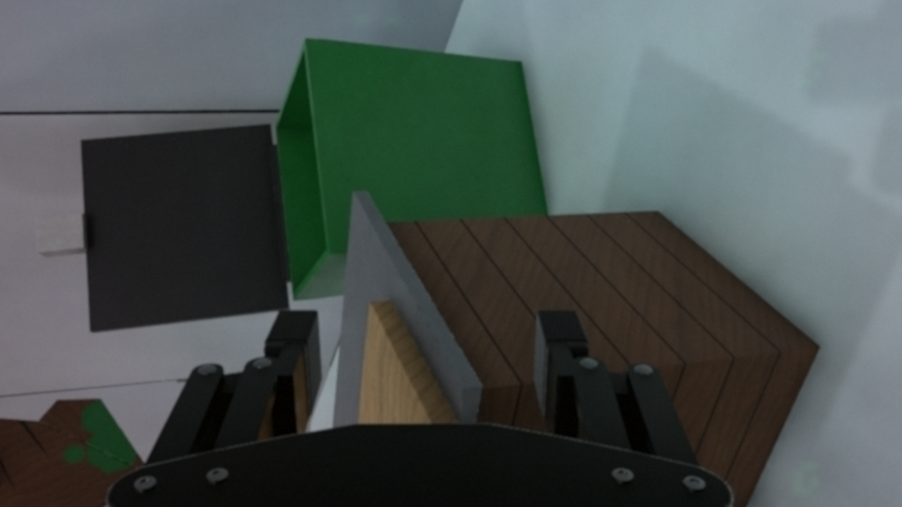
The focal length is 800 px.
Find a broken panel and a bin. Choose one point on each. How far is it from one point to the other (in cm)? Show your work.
Broken panel: pixel (17, 469), depth ≈ 42.1 cm
Bin: pixel (406, 121), depth ≈ 38.0 cm
Difference across the image ≈ 27.1 cm
Depth difference = 42.1 - 38.0 = 4.1 cm
Straight-line distance = sqrt(difference across the image^2 + depth difference^2) = sqrt(27.1^2 + 4.1^2) = 27.4 cm
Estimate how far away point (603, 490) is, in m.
0.116
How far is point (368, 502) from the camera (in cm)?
11.3
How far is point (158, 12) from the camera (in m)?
0.435
